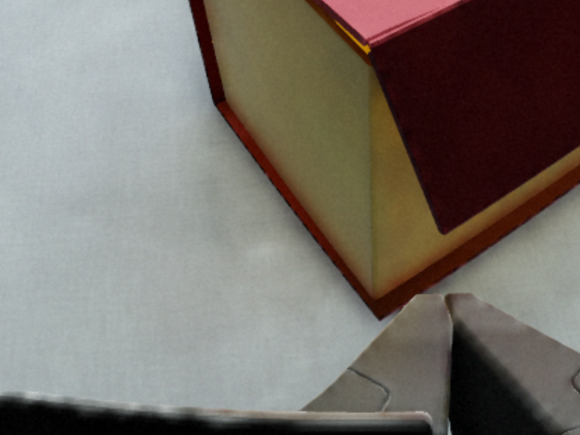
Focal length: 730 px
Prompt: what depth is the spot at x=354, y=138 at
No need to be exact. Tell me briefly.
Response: The scene depth at the spot at x=354, y=138 is 6 inches.

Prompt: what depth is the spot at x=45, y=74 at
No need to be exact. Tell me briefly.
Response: The scene depth at the spot at x=45, y=74 is 11 inches.

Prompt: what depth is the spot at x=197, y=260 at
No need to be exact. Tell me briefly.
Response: The scene depth at the spot at x=197, y=260 is 9 inches.

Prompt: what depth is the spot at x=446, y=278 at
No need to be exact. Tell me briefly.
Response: The scene depth at the spot at x=446, y=278 is 8 inches.

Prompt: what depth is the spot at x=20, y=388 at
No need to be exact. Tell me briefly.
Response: The scene depth at the spot at x=20, y=388 is 8 inches.

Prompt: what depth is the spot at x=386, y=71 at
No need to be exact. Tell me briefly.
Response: The scene depth at the spot at x=386, y=71 is 5 inches.

